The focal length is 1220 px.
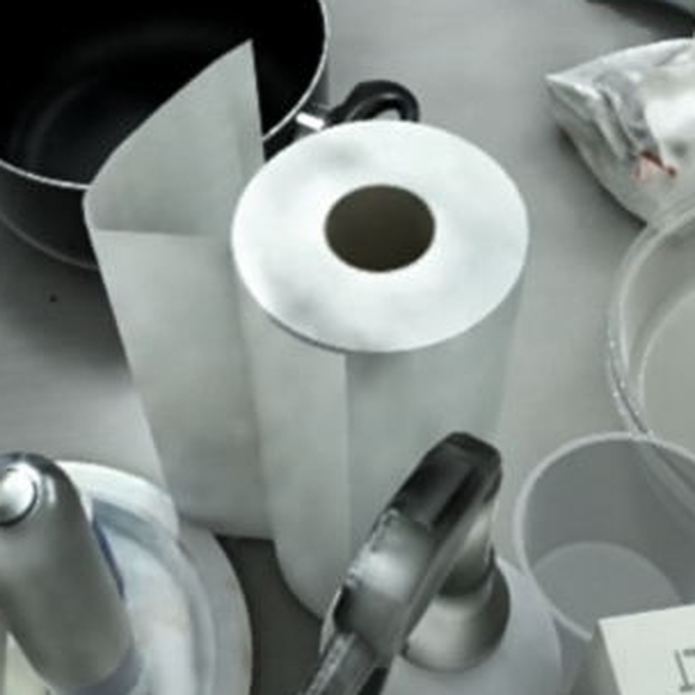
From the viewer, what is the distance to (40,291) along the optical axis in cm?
77.7

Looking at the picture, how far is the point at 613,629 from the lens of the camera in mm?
476

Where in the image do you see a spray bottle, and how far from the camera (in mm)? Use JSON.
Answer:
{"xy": [414, 648], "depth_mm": 463}

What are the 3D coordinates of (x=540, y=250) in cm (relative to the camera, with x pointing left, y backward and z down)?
(-12.4, -78.9, -6.3)

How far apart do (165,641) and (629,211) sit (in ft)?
1.322

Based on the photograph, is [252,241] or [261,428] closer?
[252,241]

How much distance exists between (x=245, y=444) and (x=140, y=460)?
0.481ft

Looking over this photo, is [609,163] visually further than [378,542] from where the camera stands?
Yes

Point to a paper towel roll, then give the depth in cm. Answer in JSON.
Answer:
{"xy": [373, 238], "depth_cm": 48.5}

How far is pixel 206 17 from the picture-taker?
877 millimetres

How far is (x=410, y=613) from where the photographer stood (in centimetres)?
35.0

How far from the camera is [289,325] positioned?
42.2 centimetres

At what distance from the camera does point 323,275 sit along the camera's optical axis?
434 millimetres

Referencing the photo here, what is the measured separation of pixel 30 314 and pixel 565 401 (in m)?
0.336

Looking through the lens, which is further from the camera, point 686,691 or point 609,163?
point 609,163

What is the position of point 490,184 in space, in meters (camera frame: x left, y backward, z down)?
(-0.053, -0.456, -0.061)

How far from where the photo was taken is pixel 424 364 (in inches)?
16.70

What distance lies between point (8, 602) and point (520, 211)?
0.812 ft

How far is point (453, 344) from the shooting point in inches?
16.54
